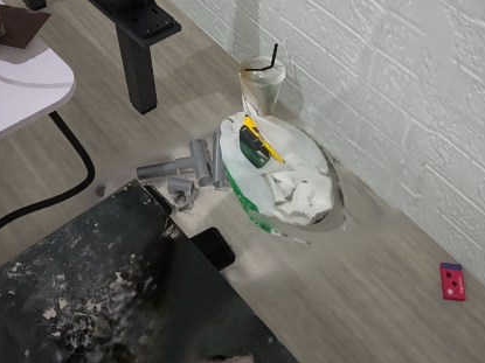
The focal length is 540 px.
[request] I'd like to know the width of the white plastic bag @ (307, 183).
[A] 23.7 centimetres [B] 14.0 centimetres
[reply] [A]
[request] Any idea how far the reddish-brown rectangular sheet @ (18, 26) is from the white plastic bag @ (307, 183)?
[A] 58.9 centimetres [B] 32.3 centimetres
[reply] [A]
